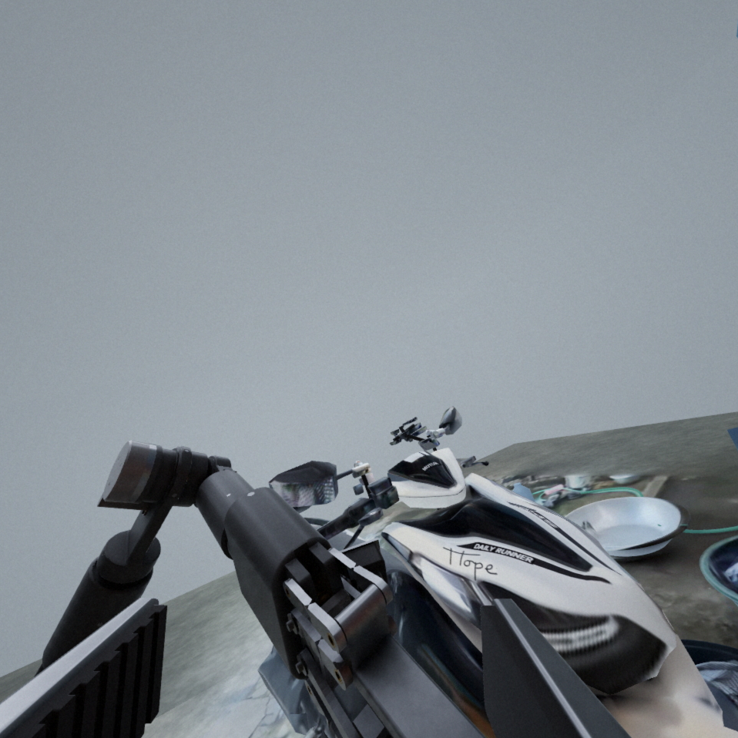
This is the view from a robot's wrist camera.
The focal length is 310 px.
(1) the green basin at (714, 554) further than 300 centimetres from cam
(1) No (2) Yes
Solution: 1
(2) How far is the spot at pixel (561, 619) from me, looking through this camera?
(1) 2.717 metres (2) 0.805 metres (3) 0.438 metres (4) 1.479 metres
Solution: 3
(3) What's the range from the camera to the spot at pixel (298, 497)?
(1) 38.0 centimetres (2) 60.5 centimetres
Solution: 2
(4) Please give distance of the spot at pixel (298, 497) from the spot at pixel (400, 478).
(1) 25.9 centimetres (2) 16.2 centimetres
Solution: 1
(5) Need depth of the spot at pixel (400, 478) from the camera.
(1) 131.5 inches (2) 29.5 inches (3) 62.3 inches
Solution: 2
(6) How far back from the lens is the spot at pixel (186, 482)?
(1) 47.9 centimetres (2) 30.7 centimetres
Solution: 2
